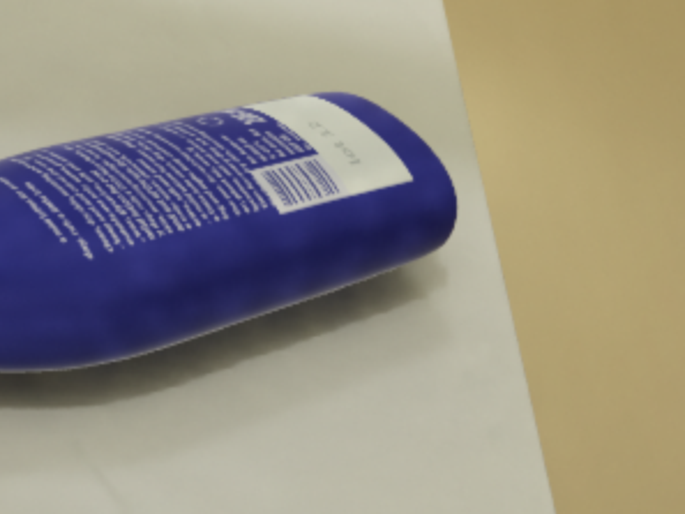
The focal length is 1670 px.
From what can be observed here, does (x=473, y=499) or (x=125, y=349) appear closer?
(x=125, y=349)

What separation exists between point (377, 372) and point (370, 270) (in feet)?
0.072

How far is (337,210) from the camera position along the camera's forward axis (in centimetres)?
34.9

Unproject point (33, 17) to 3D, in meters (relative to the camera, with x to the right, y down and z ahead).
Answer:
(-0.079, -0.062, 0.424)

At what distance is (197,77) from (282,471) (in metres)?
0.135

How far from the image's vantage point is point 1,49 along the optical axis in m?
0.409

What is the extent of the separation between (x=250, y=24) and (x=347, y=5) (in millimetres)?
38

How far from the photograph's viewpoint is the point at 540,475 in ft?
1.159

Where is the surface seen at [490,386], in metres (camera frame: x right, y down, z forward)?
(0.032, 0.028, 0.371)

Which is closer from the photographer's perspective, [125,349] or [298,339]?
[125,349]

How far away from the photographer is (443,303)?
0.388 m

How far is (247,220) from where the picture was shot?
334 millimetres

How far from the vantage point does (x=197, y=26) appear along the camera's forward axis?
447 millimetres

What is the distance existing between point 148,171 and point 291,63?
123mm

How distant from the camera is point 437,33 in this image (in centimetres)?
48.6

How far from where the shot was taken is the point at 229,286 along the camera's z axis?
0.328 meters
